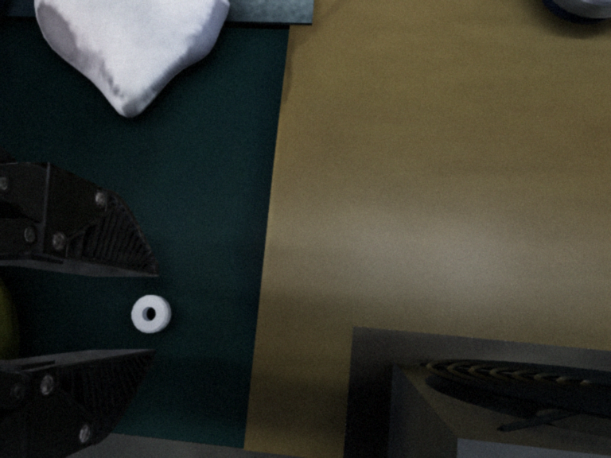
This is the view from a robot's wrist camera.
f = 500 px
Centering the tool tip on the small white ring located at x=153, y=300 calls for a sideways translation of 2 millimeters to the right.
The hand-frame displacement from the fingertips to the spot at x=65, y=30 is 41 millimeters to the left, 131 millimeters up and 6 millimeters forward.
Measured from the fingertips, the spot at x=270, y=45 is 139 millimeters away.
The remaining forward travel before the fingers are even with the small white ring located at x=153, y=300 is 19 millimeters.
